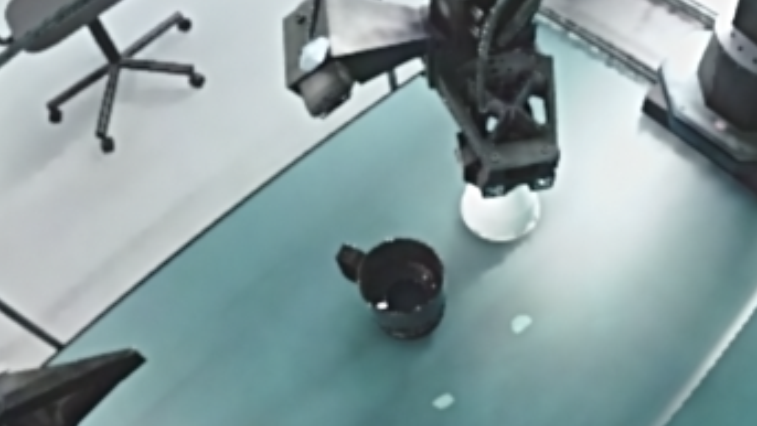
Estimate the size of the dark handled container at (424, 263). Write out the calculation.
Physical size ~ 9.2 cm
Opposite edges: (387, 240), (399, 339)
Size in the image = sqrt((399 - 387)**2 + (339 - 240)**2) = 100 px
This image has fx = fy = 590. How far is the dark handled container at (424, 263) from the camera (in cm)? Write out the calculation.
Depth = focal length * physical size / size in the image = 590 * 9.2 / 100 = 54.3 cm
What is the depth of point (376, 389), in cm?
52.4
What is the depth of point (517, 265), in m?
0.57
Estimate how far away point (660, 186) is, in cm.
59.9
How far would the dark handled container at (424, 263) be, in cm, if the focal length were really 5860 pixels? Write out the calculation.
Depth = focal length * physical size / size in the image = 5860 * 9.2 / 100 = 539.1 cm
